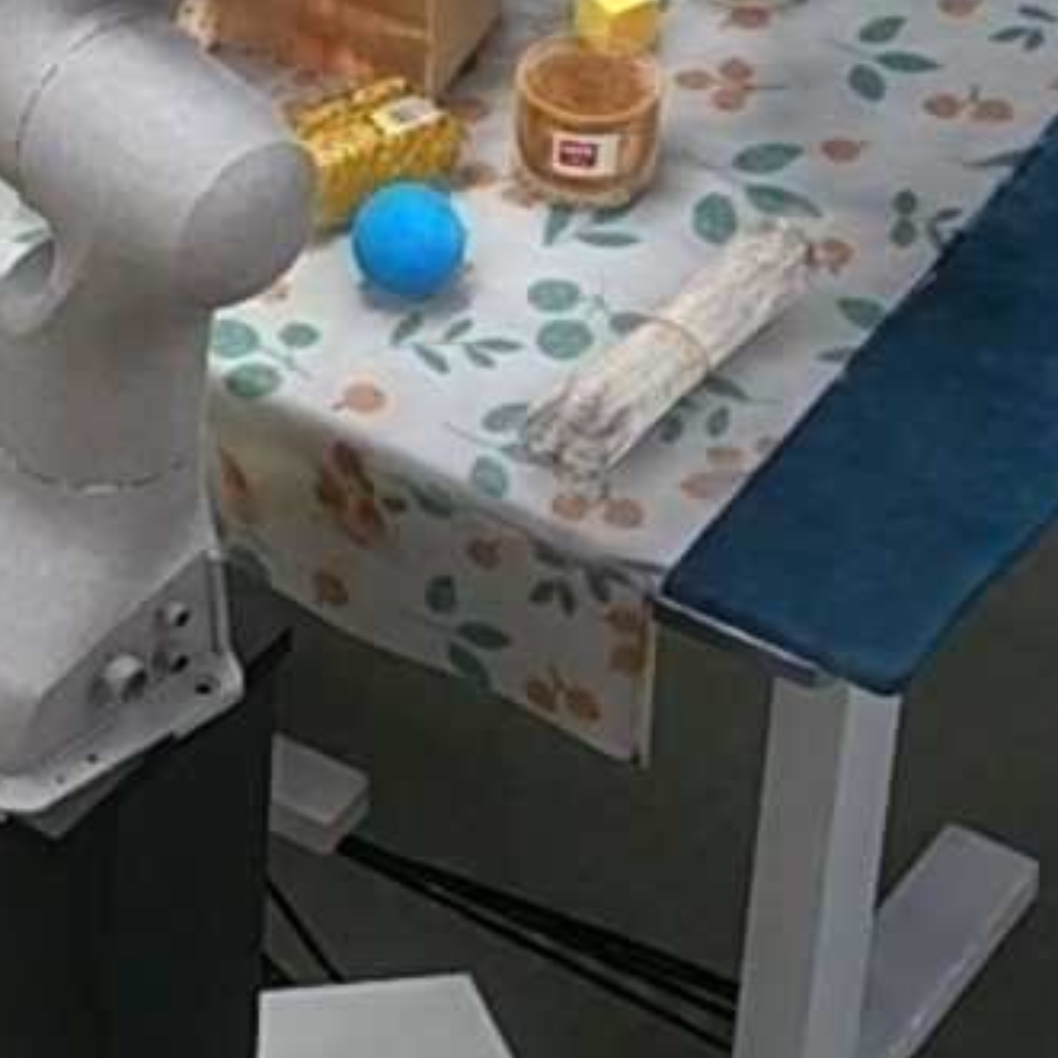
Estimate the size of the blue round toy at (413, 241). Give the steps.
Physical size ≈ 6.3 cm
Opposite edges: (352, 241), (466, 241)
Apparent size = 466 − 352 = 114 px
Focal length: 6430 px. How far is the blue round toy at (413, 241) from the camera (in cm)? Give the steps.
Depth = focal length × physical size / apparent size = 6430 × 6.3 / 114 = 355.3 cm
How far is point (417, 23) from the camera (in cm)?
368.3
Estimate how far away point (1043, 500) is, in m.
3.458
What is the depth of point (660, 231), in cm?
363.2
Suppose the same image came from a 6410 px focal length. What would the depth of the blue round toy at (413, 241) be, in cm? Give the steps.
Depth = focal length × physical size / apparent size = 6410 × 6.3 / 114 = 354.2 cm
